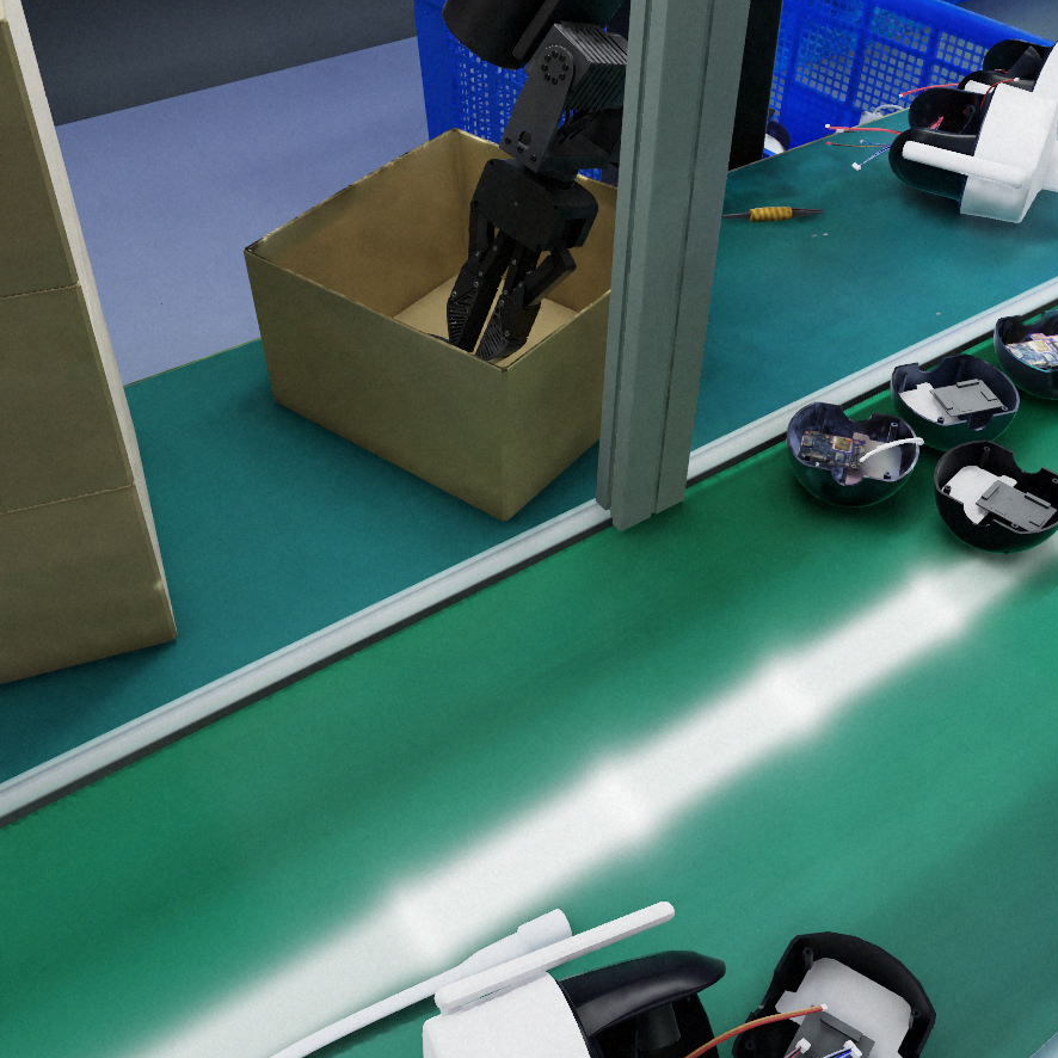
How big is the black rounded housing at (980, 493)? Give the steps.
Actual span ≈ 11.1 cm
Opposite edges: (935, 470), (1056, 531)
Span in the image = √((1056 − 935)² + (531 − 470)²) = 136 px
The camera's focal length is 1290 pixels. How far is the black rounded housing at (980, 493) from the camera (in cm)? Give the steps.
Depth = focal length × actual span / span in the image = 1290 × 11.1 / 136 = 105.3 cm
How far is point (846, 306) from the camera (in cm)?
131.2
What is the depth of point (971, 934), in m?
0.810
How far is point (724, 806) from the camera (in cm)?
87.2
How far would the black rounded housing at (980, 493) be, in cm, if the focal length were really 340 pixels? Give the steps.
Depth = focal length × actual span / span in the image = 340 × 11.1 / 136 = 27.8 cm
